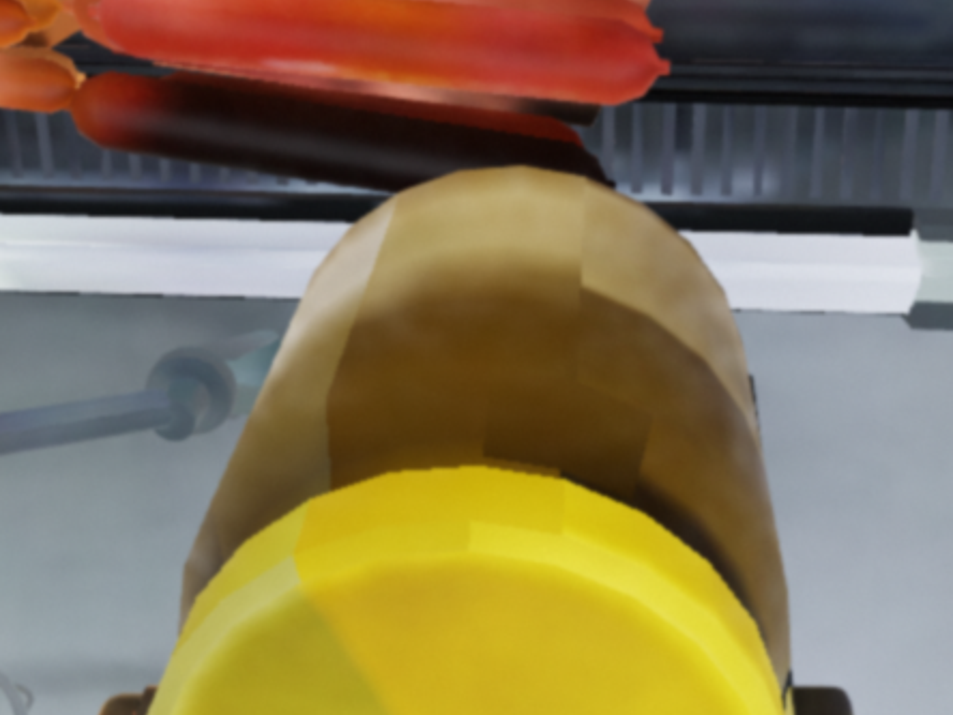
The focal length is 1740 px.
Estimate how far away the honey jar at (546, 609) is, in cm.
18.3
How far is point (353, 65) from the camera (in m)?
0.541
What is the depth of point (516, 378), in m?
0.179
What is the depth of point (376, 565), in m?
0.155
